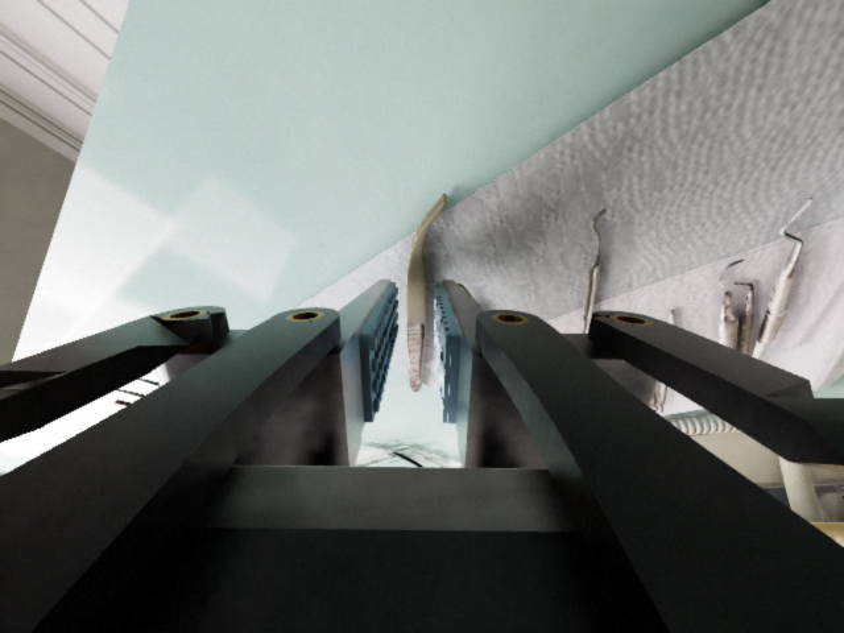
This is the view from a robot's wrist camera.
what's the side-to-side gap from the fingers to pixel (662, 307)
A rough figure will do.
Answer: right: 5 inches
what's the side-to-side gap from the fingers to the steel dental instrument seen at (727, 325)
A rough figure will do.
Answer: right: 6 inches
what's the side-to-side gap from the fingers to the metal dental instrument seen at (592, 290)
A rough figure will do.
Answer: right: 3 inches
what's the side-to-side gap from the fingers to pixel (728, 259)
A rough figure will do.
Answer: right: 5 inches
